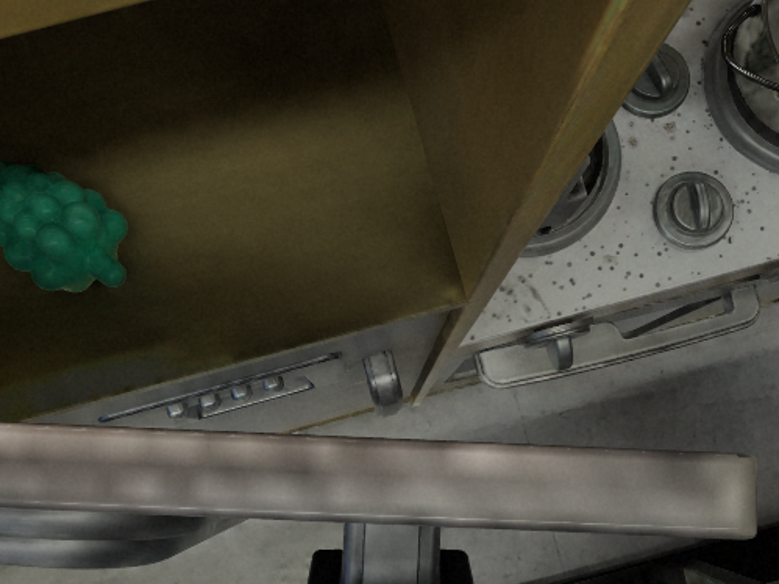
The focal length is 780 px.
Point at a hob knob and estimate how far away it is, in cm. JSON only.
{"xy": [698, 208], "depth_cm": 50.3}
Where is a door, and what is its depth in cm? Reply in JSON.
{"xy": [386, 502], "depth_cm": 8.0}
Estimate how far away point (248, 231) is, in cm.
33.2
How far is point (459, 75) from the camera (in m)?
0.230
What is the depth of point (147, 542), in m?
0.122
